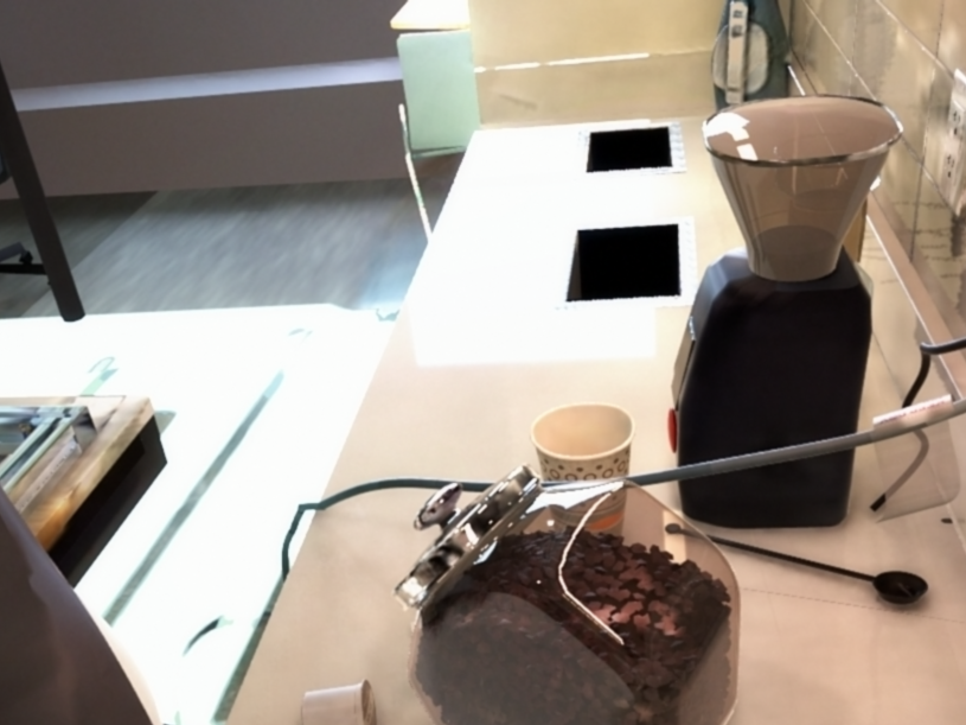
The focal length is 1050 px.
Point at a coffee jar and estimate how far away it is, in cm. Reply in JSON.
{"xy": [601, 665], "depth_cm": 59.9}
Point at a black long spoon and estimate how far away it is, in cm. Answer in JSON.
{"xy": [903, 593], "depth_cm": 83.2}
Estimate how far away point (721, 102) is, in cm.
188.1
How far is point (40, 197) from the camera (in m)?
1.387
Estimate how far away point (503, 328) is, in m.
1.316
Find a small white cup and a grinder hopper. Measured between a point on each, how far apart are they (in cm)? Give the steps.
Small white cup: pixel (339, 710), depth: about 74.3 cm
Grinder hopper: pixel (848, 132), depth: about 74.7 cm
Offset across the image: about 54.8 cm
Depth offset = 74.7 - 74.3 = 0.4 cm
Distance = sqrt(offset across the image^2 + depth offset^2) = sqrt(54.8^2 + 0.4^2) = 54.8 cm
